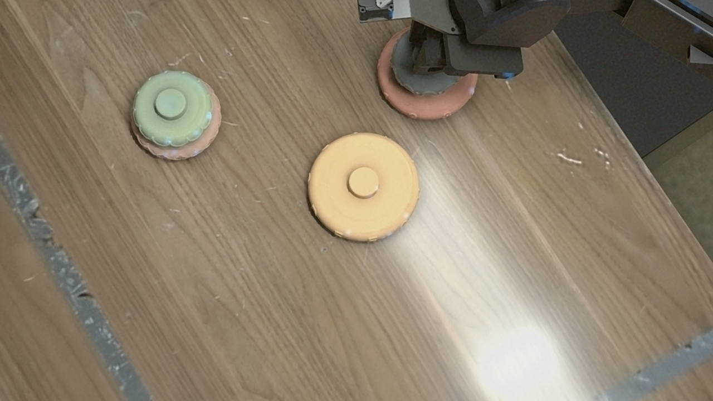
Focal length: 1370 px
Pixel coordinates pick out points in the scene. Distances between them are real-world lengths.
point x=464, y=231 ↔ point x=176, y=74 distance:
10.9 inches
point x=232, y=344 distance to camera:
44.6 inches
true distance point x=232, y=344 to point x=581, y=208:
12.4 inches
point x=552, y=76 observed depth:
46.9 inches
